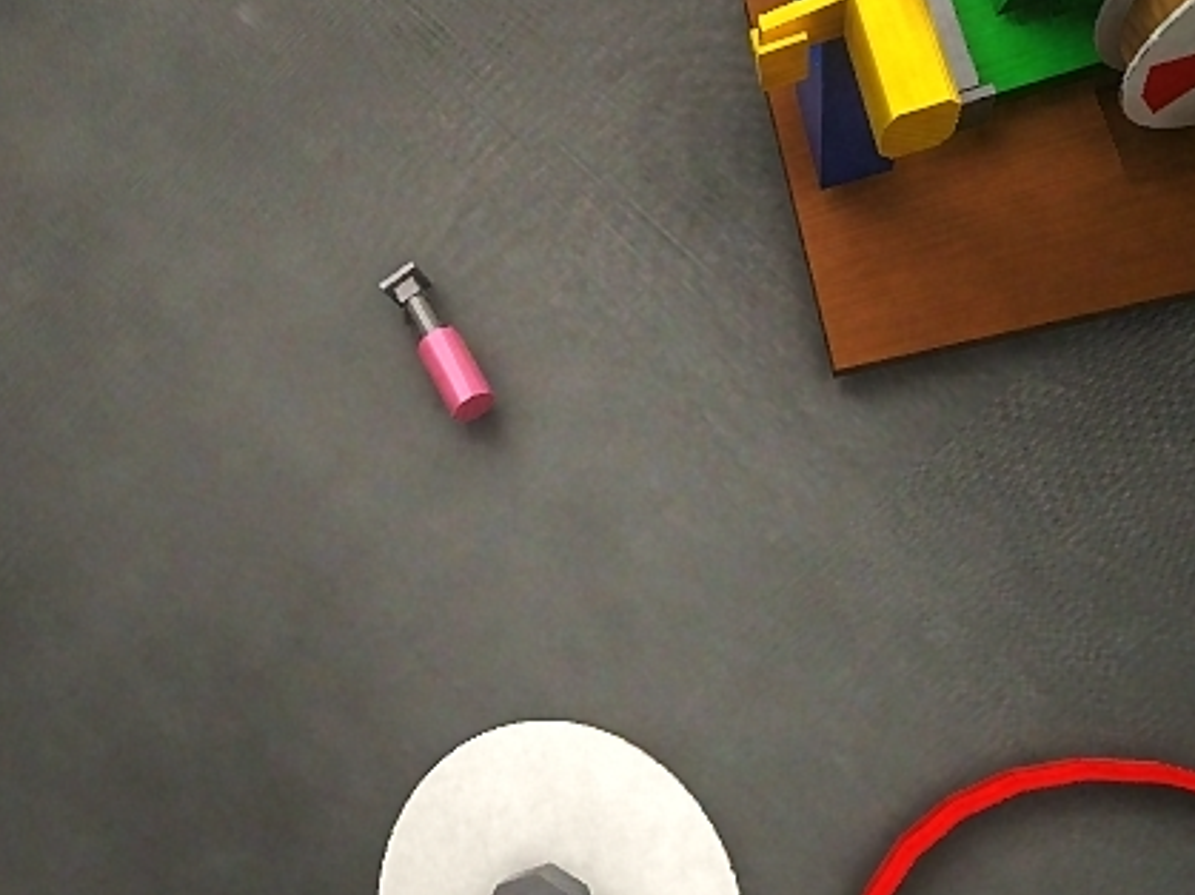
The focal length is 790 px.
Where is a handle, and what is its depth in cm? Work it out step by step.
Location: (443, 354)
Endpoints: (398, 271), (479, 415)
Apparent size = sqrt((479 - 398)^2 + (415 - 271)^2) = 165 px
Real size: about 5.7 cm
Depth = focal length * real size / apparent size = 790 * 5.7 / 165 = 27.3 cm
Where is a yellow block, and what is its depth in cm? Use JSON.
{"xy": [899, 104], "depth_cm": 15.1}
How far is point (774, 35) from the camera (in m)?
0.168
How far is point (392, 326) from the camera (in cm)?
28.0
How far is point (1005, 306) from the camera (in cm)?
20.8
